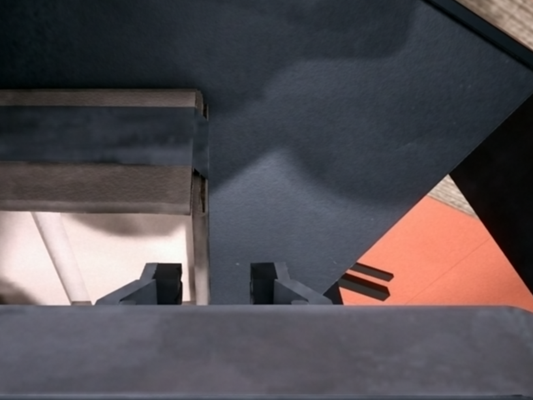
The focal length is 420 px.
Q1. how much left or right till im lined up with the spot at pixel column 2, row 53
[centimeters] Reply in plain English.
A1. The sideways correction needed to align the end effector with the spot at pixel column 2, row 53 is 11.7 centimeters to the left.

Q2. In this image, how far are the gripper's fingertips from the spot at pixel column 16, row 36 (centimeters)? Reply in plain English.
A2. The Euclidean distance from the gripper fingertips to the spot at pixel column 16, row 36 is 16.5 centimeters.

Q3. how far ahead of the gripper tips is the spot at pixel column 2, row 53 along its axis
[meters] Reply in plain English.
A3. For the fingertips to be even with the spot at pixel column 2, row 53, the arm must advance 0.080 meters.

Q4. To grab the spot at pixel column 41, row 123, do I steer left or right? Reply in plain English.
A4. With the gripper as reference, the spot at pixel column 41, row 123 sits to the left.

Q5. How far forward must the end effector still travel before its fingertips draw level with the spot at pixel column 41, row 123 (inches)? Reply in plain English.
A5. The along-axis distance from the fingertips to the spot at pixel column 41, row 123 works out to 1.8 inches.

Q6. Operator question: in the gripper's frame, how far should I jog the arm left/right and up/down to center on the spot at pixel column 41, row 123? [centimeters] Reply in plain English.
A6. Aligning the claw with the spot at pixel column 41, row 123 in the gripper frame takes 8.6 centimeters to the left and 5.8 centimeters up.

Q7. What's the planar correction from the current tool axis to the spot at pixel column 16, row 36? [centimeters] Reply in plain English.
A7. To center the spot at pixel column 16, row 36 on the tool axis, the gripper moves 10.7 centimeters to the left and 10.0 centimeters up.

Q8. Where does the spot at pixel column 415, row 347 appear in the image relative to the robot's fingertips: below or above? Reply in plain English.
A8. The spot at pixel column 415, row 347 appears below the robot's fingertips in the image.

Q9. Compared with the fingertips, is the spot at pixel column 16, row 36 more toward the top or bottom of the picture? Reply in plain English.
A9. The spot at pixel column 16, row 36 is closer to the top edge than the fingertips.

